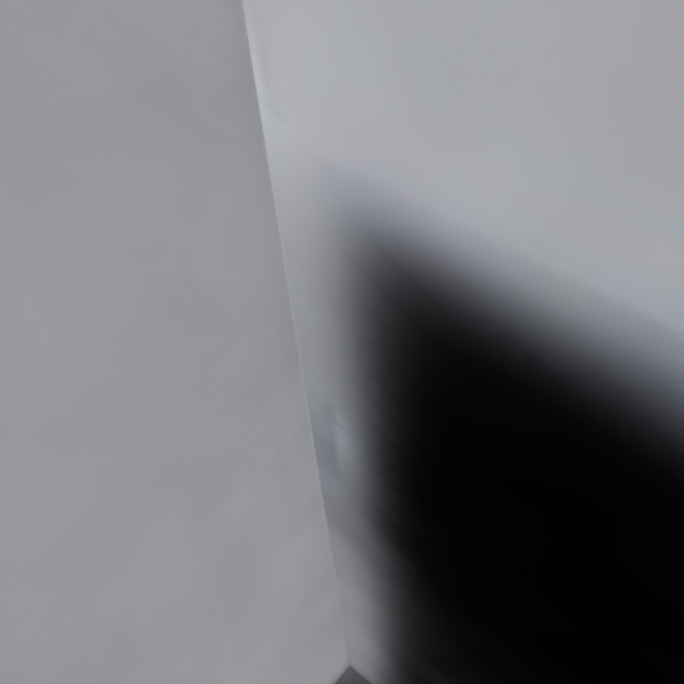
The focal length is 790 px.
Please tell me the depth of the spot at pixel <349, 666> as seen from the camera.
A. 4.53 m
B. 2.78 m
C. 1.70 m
C
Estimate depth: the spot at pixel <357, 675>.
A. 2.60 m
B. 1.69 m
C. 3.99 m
B
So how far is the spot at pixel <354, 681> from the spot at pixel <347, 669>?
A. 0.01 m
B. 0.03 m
B
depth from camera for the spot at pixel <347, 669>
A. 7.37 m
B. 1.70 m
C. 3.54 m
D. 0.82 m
B
